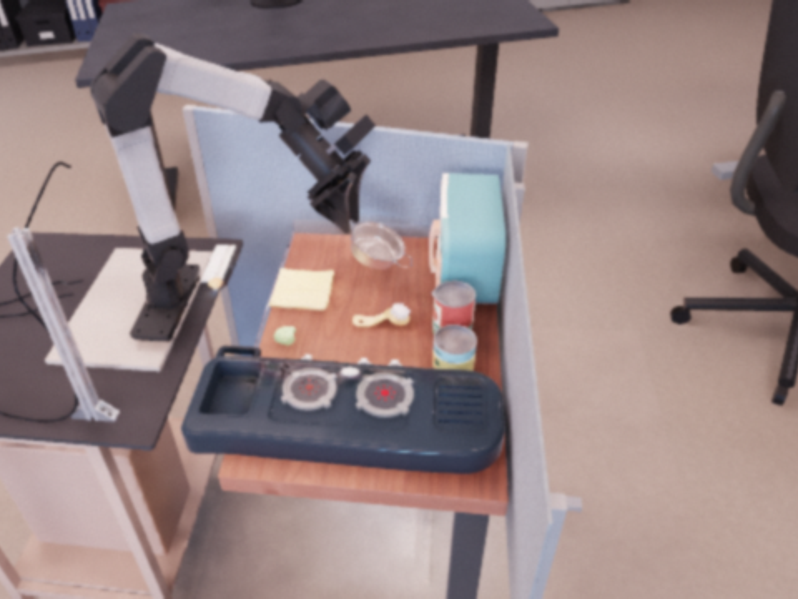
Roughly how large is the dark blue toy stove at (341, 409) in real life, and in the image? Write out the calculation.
Physical size ≈ 44.4 cm
Opposite edges: (192, 397), (503, 422)
Size in the image = √((503 − 192)² + (422 − 397)²) = 312 px
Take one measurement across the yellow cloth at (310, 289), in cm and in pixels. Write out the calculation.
Physical size ≈ 10.4 cm
Opposite edges: (274, 287), (330, 291)
Size in the image = √((330 − 274)² + (291 − 287)²) = 56 px
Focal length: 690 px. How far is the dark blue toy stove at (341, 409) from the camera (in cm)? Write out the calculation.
Distance from the camera = focal length × physical size / size in the image = 690 × 44.4 / 312 = 98.2 cm
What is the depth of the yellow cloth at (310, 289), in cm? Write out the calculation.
Distance from the camera = focal length × physical size / size in the image = 690 × 10.4 / 56 = 128.1 cm
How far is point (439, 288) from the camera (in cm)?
112.6
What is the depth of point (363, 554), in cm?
163.3
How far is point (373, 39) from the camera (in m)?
2.186
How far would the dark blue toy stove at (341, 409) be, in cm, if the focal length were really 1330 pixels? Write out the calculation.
Distance from the camera = focal length × physical size / size in the image = 1330 × 44.4 / 312 = 189.3 cm
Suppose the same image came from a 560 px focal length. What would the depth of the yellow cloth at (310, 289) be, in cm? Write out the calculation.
Distance from the camera = focal length × physical size / size in the image = 560 × 10.4 / 56 = 104.0 cm
